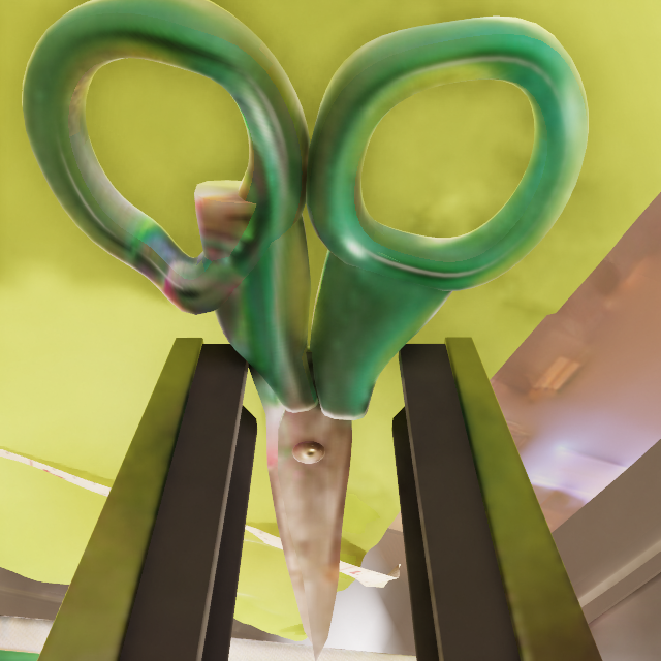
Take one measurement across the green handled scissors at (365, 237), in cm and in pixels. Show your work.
Real span ≈ 5.5 cm
Endpoints: (218, 321), (588, 113)
Span in the image = √((588 - 218)² + (321 - 113)²) = 424 px
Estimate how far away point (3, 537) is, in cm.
17.5
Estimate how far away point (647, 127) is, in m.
0.11
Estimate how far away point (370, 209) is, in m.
0.12
